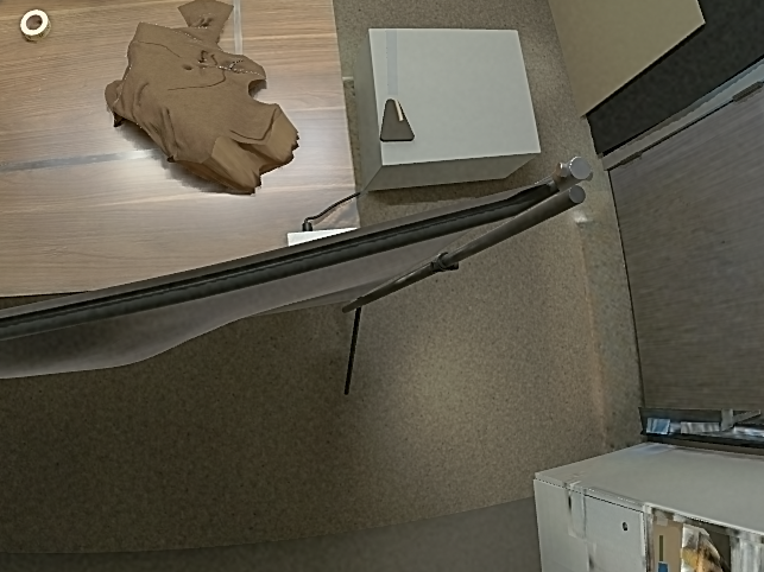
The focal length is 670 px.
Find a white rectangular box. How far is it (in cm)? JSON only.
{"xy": [435, 97], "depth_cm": 206.5}
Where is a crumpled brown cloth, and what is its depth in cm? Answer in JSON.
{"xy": [191, 129], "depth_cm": 123.9}
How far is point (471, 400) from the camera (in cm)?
215.4
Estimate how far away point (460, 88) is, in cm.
208.5
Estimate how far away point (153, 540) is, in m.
1.912
